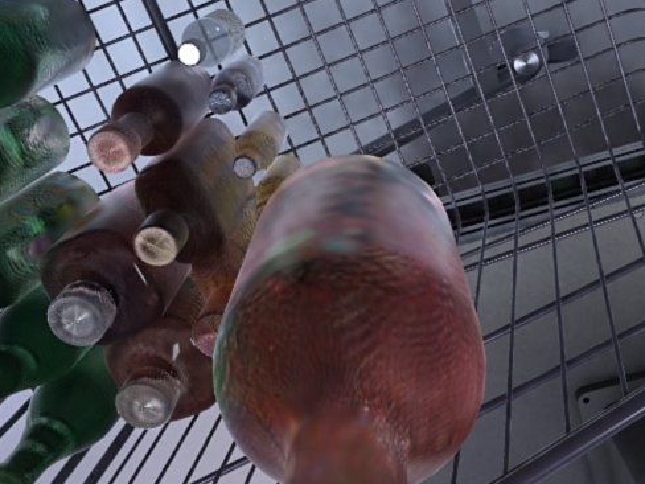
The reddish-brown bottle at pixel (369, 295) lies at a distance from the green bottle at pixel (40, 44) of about 421 mm.
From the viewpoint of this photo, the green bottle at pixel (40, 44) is 535 mm away.
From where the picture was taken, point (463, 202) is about 794 mm away.
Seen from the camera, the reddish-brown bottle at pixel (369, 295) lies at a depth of 188 mm.
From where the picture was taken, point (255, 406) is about 191 mm away.
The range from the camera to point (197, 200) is 537 mm.
